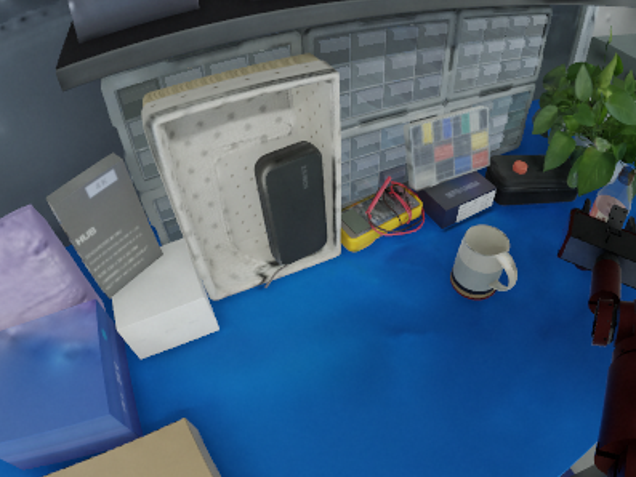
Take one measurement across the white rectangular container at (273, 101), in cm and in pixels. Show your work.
Real size ≈ 25.0 cm
Edges: (169, 199), (341, 154)
Size in the image = √((341 - 169)² + (199 - 154)²) = 178 px
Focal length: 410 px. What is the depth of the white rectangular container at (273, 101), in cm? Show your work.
Depth = focal length × real size / size in the image = 410 × 25.0 / 178 = 57.6 cm
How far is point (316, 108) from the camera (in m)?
0.578
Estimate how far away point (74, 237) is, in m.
0.453
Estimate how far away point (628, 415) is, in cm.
26.6
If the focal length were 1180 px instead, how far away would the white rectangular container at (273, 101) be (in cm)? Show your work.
Depth = focal length × real size / size in the image = 1180 × 25.0 / 178 = 165.7 cm
